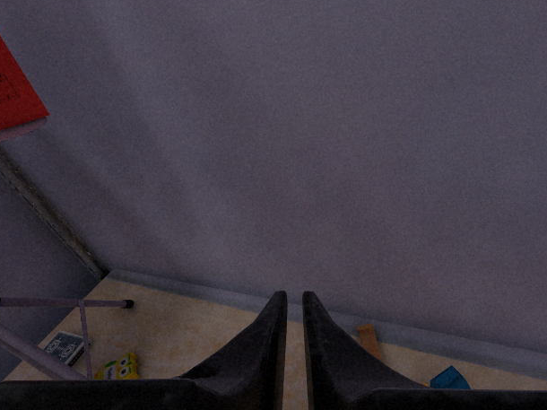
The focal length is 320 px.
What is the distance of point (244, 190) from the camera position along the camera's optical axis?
0.465 m

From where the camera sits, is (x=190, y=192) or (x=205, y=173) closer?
(x=205, y=173)

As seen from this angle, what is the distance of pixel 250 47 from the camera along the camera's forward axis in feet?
1.078

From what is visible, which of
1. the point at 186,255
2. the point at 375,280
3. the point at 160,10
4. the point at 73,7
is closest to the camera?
the point at 160,10

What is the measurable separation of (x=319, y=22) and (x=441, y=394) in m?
0.317

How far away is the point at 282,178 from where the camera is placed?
42.0cm

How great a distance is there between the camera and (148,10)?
35.1 cm

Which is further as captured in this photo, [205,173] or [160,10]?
[205,173]

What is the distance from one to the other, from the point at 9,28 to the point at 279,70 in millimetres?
386

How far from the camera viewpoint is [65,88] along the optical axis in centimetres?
48.4

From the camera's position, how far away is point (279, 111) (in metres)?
0.360

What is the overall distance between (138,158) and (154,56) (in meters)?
0.181

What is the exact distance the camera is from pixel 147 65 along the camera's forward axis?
396 mm

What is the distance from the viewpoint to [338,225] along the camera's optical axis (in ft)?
1.417

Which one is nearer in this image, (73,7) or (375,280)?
(73,7)

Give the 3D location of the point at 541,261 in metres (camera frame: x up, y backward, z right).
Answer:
(-0.065, -0.338, 0.305)

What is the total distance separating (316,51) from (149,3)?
18.5cm

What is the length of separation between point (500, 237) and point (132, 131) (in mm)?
505

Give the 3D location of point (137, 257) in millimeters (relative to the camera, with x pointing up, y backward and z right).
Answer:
(-122, -754, -312)

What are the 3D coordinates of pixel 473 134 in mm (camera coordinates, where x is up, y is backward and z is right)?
(66, -288, 189)

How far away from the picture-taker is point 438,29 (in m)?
0.252

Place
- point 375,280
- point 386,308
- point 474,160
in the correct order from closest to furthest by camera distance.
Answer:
point 474,160 < point 375,280 < point 386,308

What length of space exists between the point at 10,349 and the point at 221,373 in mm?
534
